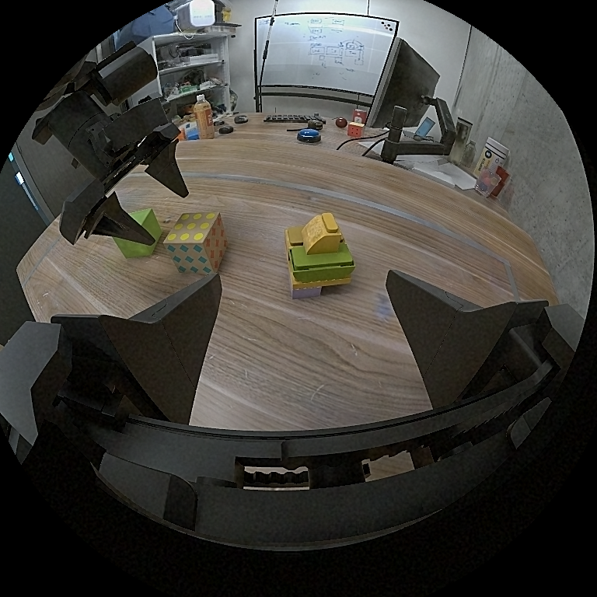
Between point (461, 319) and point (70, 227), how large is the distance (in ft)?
0.867

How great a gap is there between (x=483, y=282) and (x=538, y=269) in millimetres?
304

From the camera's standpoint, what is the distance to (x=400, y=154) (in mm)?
514

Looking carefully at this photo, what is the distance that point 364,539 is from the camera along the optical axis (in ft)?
0.028

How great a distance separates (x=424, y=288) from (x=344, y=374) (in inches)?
5.83

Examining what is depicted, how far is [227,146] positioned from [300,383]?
0.662 meters

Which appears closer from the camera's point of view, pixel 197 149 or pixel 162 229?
pixel 162 229

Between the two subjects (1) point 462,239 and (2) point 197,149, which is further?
(2) point 197,149

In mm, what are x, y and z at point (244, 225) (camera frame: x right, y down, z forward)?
(-82, -112, 321)

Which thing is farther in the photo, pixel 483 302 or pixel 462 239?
pixel 462 239

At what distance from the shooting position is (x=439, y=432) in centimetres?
2.9

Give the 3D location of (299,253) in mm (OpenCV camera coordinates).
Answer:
(1, -45, 217)

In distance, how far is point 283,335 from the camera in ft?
0.747

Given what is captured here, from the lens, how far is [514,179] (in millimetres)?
492

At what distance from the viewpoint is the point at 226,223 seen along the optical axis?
32.3 cm

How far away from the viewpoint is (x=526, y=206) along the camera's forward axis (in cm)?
43.6

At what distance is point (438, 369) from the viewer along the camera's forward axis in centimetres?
7.3
